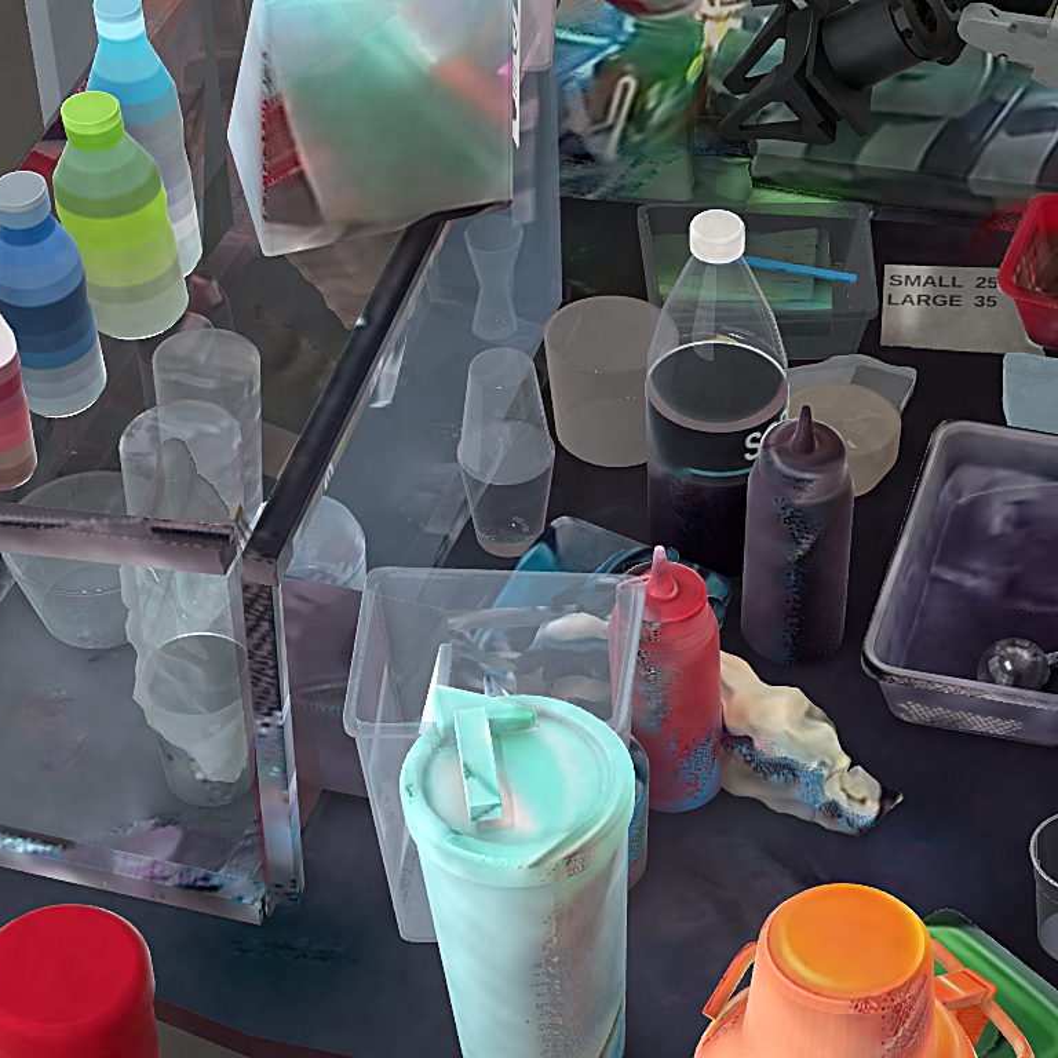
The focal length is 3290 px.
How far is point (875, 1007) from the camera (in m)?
1.525
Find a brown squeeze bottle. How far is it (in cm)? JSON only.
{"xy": [802, 514], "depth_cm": 204.0}
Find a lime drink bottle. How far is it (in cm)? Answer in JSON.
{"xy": [135, 233], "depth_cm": 189.7}
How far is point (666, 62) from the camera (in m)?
2.396
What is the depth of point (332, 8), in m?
1.906
